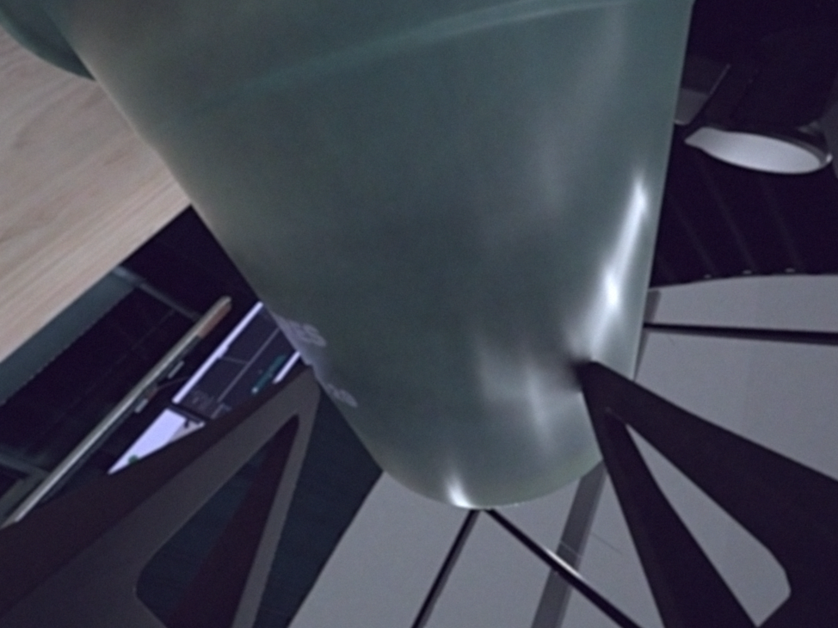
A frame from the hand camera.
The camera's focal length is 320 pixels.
Which way should you move, and how far in each direction, so you point directly at the spot at (48, 175)? (in m) 0.215 m to the left, then 0.051 m up
please estimate depth for the spot at (48, 175)
(in m) Around 0.170 m
The gripper must shift which way to line up with the spot at (90, 162), left or right? Left
In the wrist-mounted camera's frame, is an up or a down shift needed to point at the spot at (90, 162)? Up
